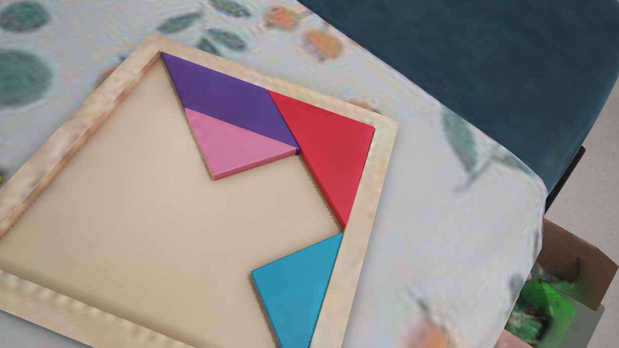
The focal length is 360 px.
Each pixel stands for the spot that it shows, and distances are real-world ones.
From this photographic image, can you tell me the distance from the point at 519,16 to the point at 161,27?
0.221 m

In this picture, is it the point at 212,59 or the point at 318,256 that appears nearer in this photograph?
the point at 318,256

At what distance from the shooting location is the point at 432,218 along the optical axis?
14.6 centimetres

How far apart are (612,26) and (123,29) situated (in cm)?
30.8

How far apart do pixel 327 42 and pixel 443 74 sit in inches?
2.54

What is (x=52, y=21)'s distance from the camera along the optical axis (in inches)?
6.72

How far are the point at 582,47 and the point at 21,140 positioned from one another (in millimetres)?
303

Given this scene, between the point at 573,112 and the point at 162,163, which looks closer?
the point at 162,163

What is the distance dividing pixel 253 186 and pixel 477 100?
12.7cm

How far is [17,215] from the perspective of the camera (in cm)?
11.7

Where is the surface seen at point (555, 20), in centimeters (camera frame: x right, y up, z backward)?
(16.4, 10.2, -24.3)

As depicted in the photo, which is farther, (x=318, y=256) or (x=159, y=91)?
(x=159, y=91)

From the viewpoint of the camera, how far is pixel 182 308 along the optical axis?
0.367 feet

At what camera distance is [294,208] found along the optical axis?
136mm

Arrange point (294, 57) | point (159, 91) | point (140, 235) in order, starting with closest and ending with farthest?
point (140, 235) → point (159, 91) → point (294, 57)

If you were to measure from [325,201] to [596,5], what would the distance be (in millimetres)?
269

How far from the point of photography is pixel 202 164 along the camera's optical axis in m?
0.139

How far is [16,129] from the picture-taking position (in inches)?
5.45

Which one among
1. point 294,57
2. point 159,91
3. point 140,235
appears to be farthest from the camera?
point 294,57

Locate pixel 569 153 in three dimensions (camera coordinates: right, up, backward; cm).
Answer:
(12.8, 1.0, -18.0)

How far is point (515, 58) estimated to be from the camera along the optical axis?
21.3cm

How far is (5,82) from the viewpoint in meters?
0.149

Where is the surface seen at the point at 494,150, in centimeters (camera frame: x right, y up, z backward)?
(8.6, 1.1, -17.1)
